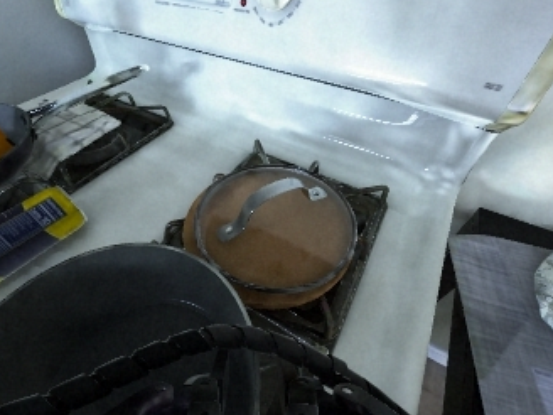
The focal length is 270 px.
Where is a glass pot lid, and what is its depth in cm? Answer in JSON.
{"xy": [292, 238], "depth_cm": 25.7}
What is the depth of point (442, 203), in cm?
35.9
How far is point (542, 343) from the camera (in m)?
0.41
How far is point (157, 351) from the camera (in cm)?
11.5
